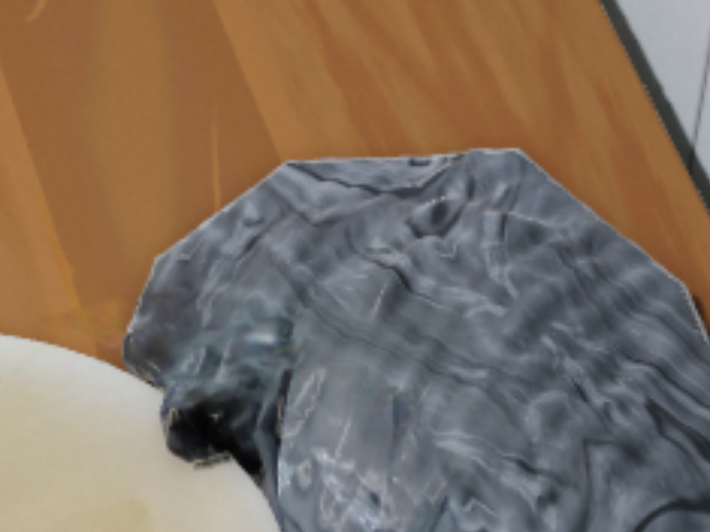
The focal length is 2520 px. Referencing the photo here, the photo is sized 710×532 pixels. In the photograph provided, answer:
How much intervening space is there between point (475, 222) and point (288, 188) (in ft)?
0.420

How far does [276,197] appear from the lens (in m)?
1.508

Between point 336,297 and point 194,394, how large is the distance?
9.7cm

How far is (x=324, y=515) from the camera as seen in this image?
4.393 feet

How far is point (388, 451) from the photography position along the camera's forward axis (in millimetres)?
1346

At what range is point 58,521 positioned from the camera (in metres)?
1.362

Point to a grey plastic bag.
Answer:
[439, 463]

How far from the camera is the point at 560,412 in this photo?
134.9 centimetres

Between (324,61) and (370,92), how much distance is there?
0.126 ft

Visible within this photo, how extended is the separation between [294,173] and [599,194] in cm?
18.6

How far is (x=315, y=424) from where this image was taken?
1.368m

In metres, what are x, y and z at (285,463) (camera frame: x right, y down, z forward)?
(-0.038, 0.107, 1.364)

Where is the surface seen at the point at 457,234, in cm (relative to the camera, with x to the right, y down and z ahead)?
(5.9, -1.8, 144.2)

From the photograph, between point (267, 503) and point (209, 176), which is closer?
point (267, 503)

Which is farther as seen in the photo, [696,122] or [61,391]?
[696,122]

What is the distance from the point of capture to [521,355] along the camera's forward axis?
137.5cm

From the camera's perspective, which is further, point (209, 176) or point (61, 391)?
point (209, 176)

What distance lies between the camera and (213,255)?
147.2 centimetres
